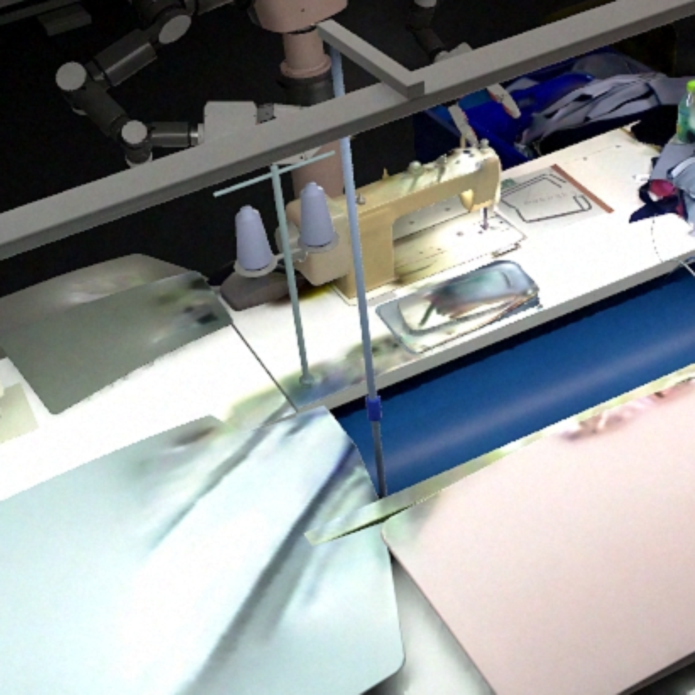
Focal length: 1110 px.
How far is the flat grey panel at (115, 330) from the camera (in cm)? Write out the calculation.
Physical size ≈ 49.7 cm
Edges: (24, 378), (207, 283)
Size in pixels = √((207 - 24)² + (378 - 283)²) = 206 px
Distance = focal length · physical size / size in pixels = 1110 · 49.7 / 206 = 267.8 cm
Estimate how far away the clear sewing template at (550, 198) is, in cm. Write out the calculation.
Physical size ≈ 22.5 cm
Edges: (502, 214), (586, 187)
Size in pixels = √((586 - 502)² + (214 - 187)²) = 88 px
Distance = focal length · physical size / size in pixels = 1110 · 22.5 / 88 = 283.8 cm
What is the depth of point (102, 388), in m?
2.43
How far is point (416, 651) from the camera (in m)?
1.82
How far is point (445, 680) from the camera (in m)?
1.77
